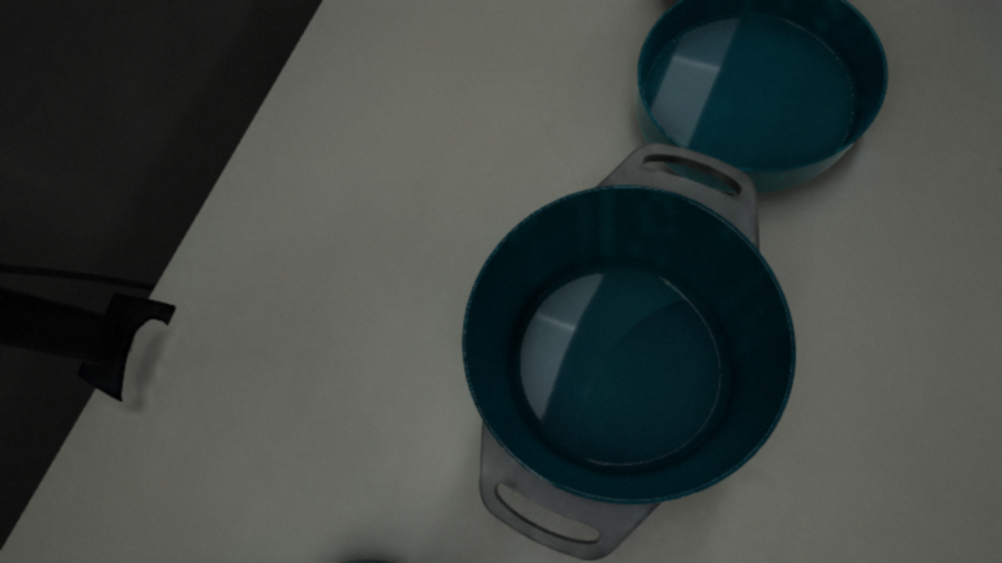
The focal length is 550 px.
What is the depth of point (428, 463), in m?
0.271
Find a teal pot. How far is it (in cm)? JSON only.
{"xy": [663, 357], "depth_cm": 26.6}
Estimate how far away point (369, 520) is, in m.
0.268
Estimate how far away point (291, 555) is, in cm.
27.0
